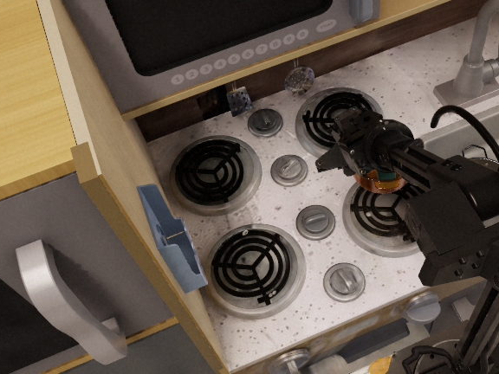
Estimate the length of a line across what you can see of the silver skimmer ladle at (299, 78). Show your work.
Physical span ≈ 4.6 cm
Endpoints: (293, 95), (305, 65)
Apparent span = √((305 − 293)² + (95 − 65)²) = 32 px
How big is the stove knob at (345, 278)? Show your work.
Physical span ≈ 3.6 cm
Endpoints: (345, 267), (345, 295)
Apparent span = 295 − 267 = 28 px
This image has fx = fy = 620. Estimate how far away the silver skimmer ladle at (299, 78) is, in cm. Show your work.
Distance = focal length × physical span ÷ apparent span = 620 × 4.6 ÷ 32 = 89.1 cm
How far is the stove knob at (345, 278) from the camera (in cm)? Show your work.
Distance = focal length × physical span ÷ apparent span = 620 × 3.6 ÷ 28 = 79.7 cm
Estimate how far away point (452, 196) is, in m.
0.391
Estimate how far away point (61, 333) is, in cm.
54.2
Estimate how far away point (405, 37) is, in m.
0.999
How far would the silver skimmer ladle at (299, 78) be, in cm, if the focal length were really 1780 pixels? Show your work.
Distance = focal length × physical span ÷ apparent span = 1780 × 4.6 ÷ 32 = 255.9 cm
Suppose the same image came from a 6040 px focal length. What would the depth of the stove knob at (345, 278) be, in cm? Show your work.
Distance = focal length × physical span ÷ apparent span = 6040 × 3.6 ÷ 28 = 776.6 cm
